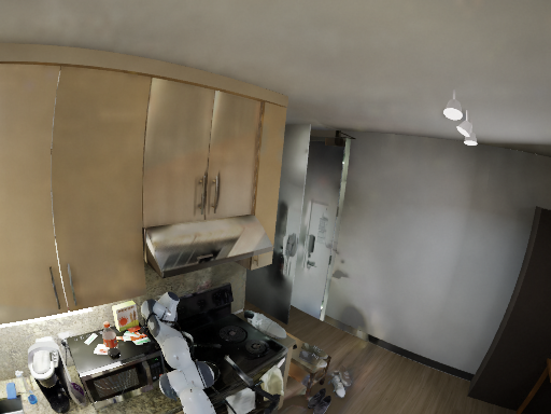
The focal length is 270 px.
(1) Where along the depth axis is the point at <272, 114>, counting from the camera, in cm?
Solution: 161.1 centimetres
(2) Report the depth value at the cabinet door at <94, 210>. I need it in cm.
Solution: 97.6 centimetres
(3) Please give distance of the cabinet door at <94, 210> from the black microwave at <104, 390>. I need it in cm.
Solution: 91.6 centimetres
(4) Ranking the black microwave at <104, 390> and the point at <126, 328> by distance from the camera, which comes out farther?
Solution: the point at <126, 328>
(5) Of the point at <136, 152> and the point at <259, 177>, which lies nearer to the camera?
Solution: the point at <136, 152>
